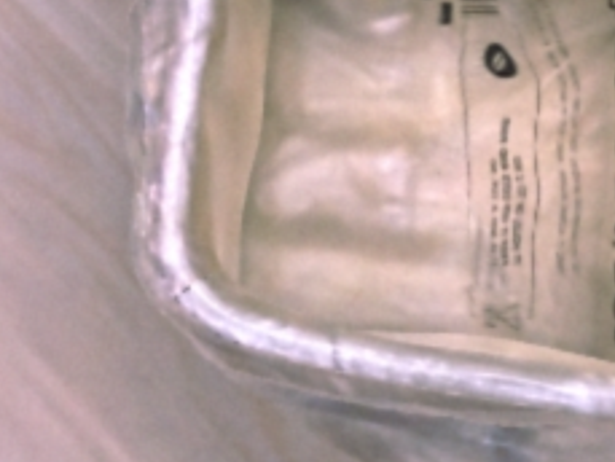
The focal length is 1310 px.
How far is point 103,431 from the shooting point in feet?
1.461

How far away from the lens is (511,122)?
45.3 cm

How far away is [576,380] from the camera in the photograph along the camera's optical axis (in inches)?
12.19

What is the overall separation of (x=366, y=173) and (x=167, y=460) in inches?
4.66

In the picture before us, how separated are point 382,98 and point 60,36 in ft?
0.383

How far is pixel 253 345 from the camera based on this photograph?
306mm

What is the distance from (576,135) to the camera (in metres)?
0.448

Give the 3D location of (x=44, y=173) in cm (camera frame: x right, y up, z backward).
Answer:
(-9.3, 2.0, -45.6)

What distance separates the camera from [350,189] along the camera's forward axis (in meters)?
0.451

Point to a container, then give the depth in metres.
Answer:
(530, 267), 0.450 metres

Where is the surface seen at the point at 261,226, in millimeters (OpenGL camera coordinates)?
(-16, 1, -444)

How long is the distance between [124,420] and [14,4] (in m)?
0.155

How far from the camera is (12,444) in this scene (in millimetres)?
443

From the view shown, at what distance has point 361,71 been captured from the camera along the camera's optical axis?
1.507 ft
